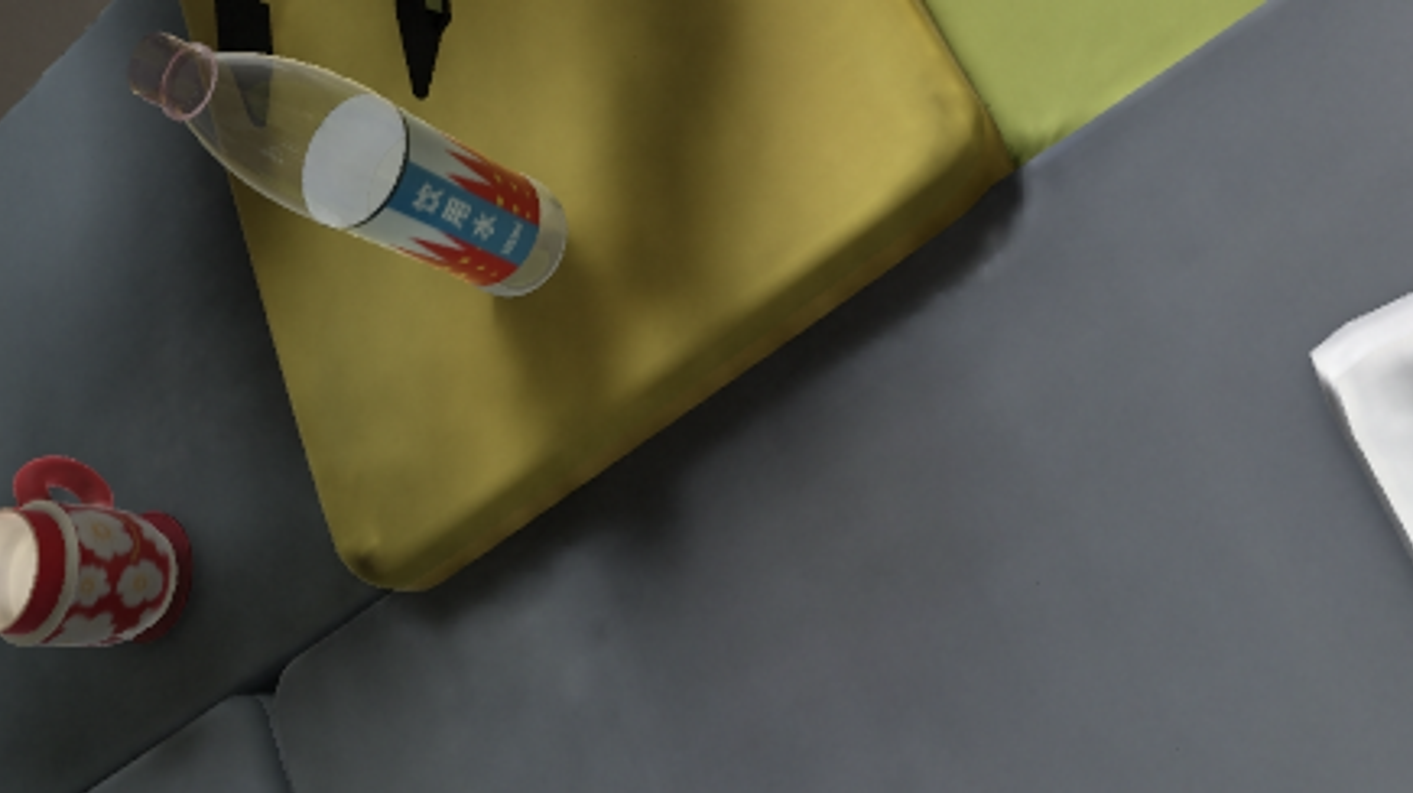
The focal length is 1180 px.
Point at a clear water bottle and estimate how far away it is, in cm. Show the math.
Position in the image: (407, 167)
Endpoints: (133, 51), (558, 263)
Span in pixels = √((558 − 133)² + (263 − 51)²) = 475 px
Real span ≈ 21.4 cm
Distance = focal length × real span ÷ span in pixels = 1180 × 21.4 ÷ 475 = 53.2 cm
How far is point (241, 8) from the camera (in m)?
0.55
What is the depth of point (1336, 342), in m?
0.49
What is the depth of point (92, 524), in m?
0.74
